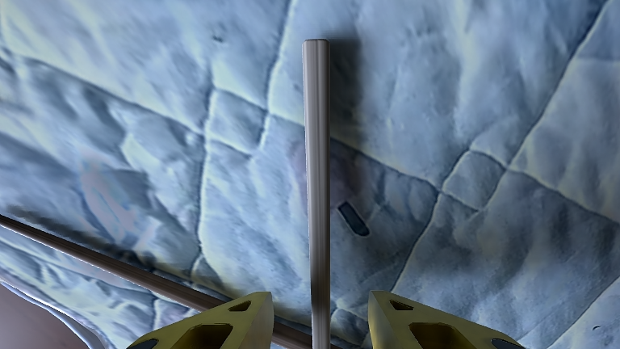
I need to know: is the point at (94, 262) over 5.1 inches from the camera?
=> No
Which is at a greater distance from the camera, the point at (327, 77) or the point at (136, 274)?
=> The point at (136, 274)
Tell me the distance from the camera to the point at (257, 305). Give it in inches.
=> About 3 inches
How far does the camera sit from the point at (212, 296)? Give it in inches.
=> About 4 inches
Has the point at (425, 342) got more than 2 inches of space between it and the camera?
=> Yes
